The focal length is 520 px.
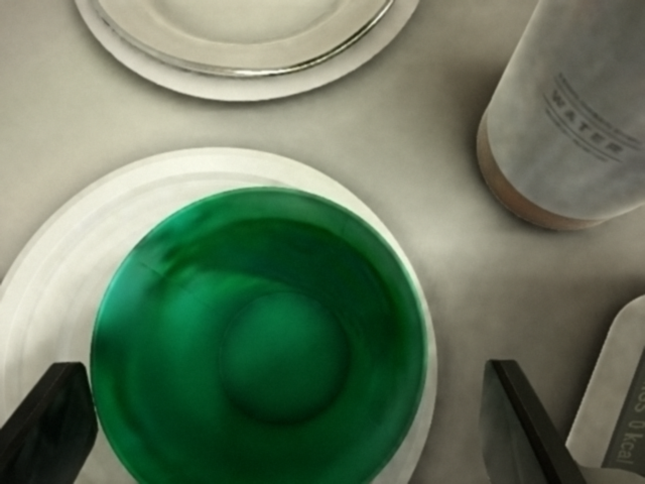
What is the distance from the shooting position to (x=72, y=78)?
25.1 cm

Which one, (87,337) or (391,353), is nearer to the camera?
(391,353)

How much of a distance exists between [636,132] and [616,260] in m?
0.10

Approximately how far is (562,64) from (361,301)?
0.09 metres

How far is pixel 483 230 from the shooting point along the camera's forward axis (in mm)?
231

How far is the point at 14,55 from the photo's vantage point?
254 millimetres

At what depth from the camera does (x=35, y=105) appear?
24.7 cm

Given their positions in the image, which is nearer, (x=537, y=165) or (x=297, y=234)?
(x=297, y=234)

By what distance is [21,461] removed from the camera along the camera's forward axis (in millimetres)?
87

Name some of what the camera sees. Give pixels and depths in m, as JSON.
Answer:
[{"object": "green cup", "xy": [239, 294], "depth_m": 0.191}]

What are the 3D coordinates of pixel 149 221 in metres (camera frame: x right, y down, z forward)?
(-0.077, -0.009, 0.229)

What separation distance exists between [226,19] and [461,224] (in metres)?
0.15

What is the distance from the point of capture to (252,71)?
0.23 m

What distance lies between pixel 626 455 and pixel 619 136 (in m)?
0.10

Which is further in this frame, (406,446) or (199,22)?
(199,22)

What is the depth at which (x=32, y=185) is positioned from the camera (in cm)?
23.7

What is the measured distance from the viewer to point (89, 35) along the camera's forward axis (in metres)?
0.26

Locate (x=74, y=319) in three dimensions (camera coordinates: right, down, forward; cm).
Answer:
(-10.6, 3.3, 22.0)
